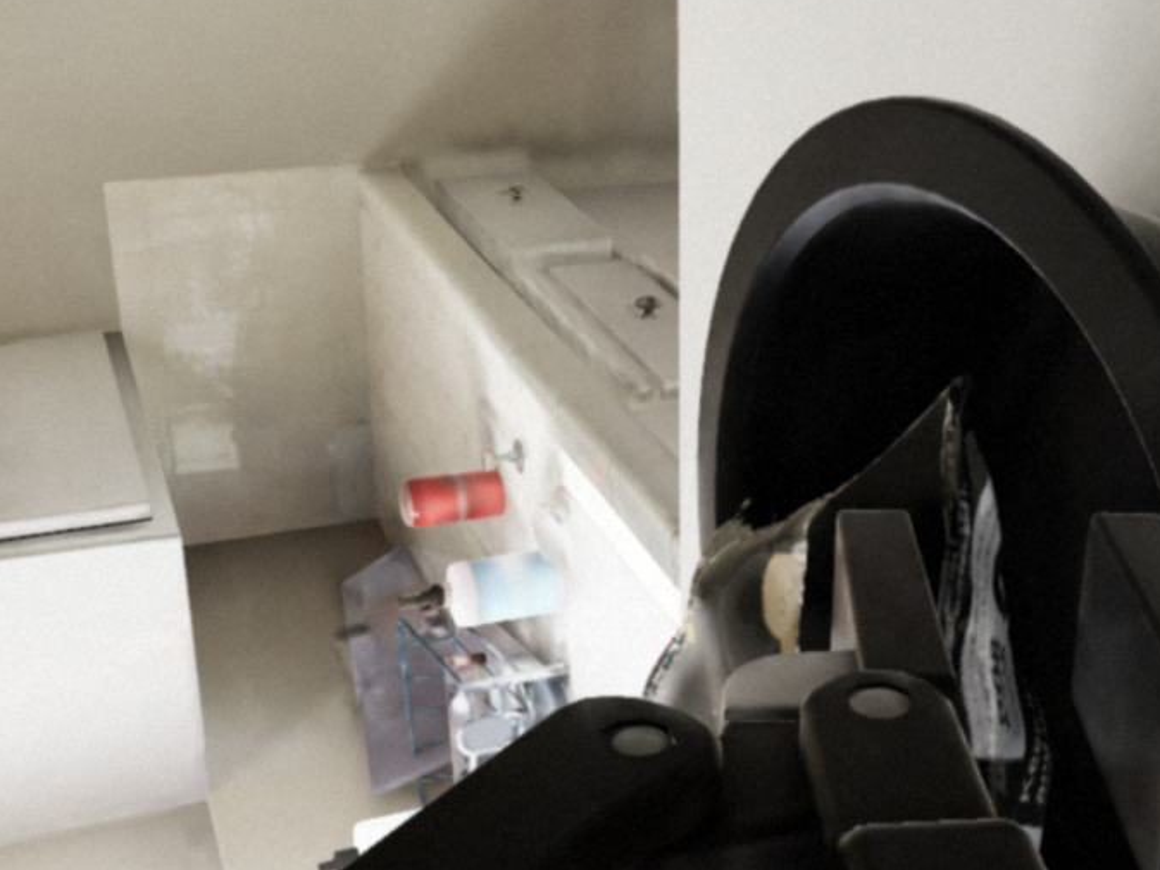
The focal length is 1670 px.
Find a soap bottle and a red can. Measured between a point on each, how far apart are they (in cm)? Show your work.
Soap bottle: pixel (523, 571), depth ≈ 171.8 cm
Red can: pixel (423, 507), depth ≈ 188.1 cm
Gap across the image ≈ 14.3 cm
Depth gap = 188.1 − 171.8 = 16.3 cm
Total distance = √(gap across the image² + depth gap²) = √(14.3² + 16.3²) = 21.7 cm
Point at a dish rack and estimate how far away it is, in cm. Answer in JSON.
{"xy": [502, 693], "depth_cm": 188.2}
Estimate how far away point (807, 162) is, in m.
0.286
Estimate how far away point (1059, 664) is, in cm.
33.3
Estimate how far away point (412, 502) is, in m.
1.879
